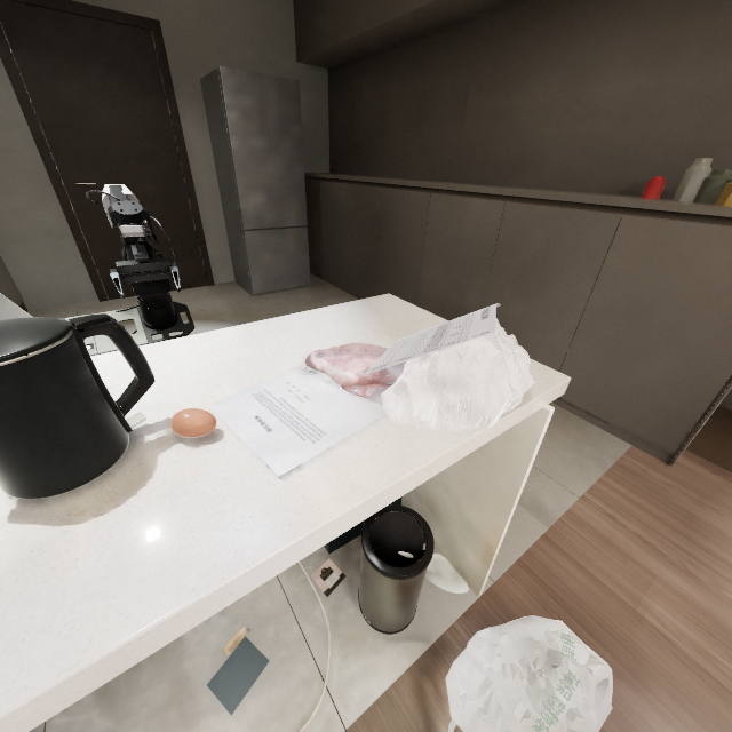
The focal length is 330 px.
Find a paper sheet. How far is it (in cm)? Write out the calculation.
Location: (402, 348)
Edge pixels: (377, 360), (495, 318)
Span in the image = √((495 - 377)² + (360 - 318)²) = 125 px
Actual span ≈ 20.7 cm
Depth = focal length · actual span / span in the image = 330 · 20.7 / 125 = 54.6 cm
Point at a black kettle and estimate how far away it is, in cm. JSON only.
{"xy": [60, 392], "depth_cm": 36.4}
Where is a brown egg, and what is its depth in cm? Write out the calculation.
Location: (183, 424)
Edge pixels: (193, 408), (193, 438)
Span in the image = 438 - 408 = 30 px
Actual span ≈ 4.2 cm
Depth = focal length · actual span / span in the image = 330 · 4.2 / 30 = 46.2 cm
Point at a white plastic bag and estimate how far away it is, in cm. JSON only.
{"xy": [487, 382], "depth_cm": 48.0}
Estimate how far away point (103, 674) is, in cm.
28.0
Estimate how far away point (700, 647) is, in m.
0.98
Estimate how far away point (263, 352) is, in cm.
71.1
